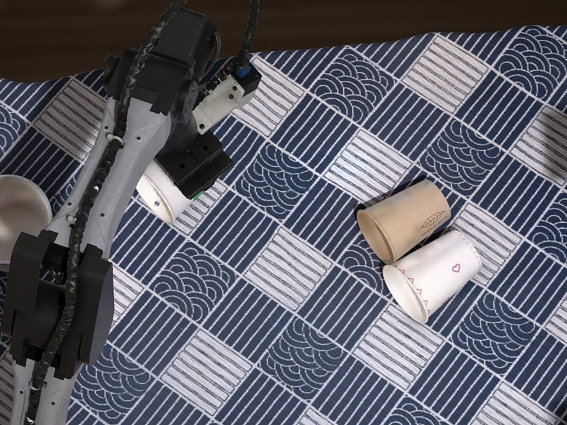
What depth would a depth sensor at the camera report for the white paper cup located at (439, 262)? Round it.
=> 2.1 m.
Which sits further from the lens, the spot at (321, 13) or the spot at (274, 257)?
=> I'd go with the spot at (321, 13).
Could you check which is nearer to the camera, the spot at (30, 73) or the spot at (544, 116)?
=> The spot at (544, 116), by the look of it.
